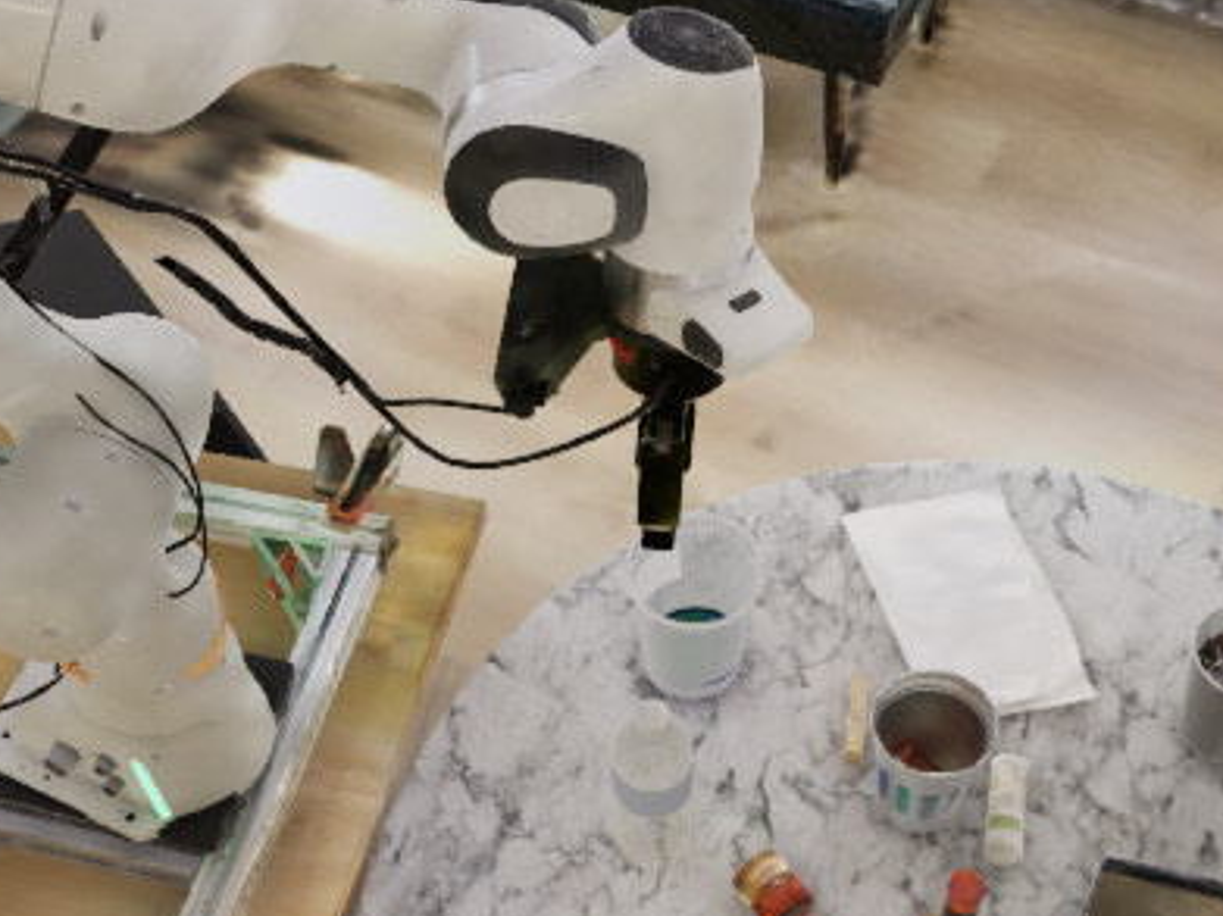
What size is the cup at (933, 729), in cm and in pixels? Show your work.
True size: about 13.5 cm
Opposite edges: (933, 669), (933, 830)
Size in pixels = 830 - 669 = 161 px
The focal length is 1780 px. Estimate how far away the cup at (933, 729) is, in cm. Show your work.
Depth = focal length * true size / size in pixels = 1780 * 13.5 / 161 = 149.3 cm
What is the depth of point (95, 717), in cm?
130.8
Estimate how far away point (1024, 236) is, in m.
2.927
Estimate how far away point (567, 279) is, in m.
1.075
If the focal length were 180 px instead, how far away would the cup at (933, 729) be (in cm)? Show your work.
Depth = focal length * true size / size in pixels = 180 * 13.5 / 161 = 15.1 cm
